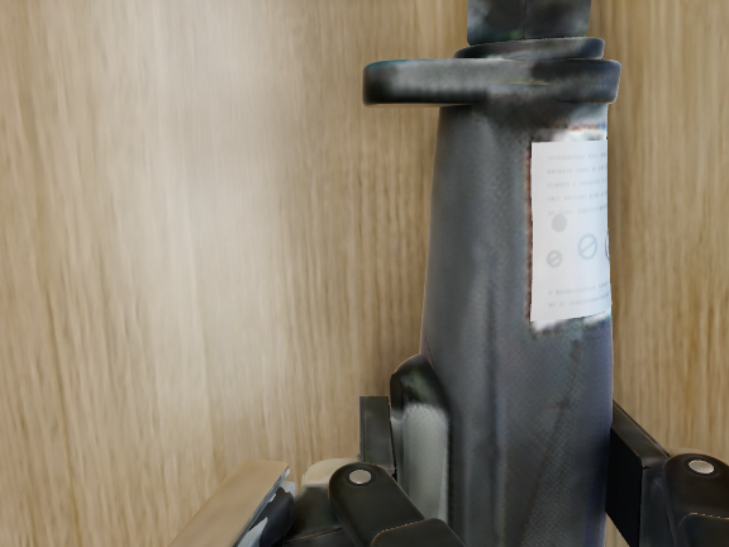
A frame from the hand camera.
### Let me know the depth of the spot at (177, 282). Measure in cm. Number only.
18.1

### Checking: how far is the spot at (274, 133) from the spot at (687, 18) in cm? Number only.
11.2

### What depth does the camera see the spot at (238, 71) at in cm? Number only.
17.1

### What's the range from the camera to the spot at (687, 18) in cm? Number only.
16.2

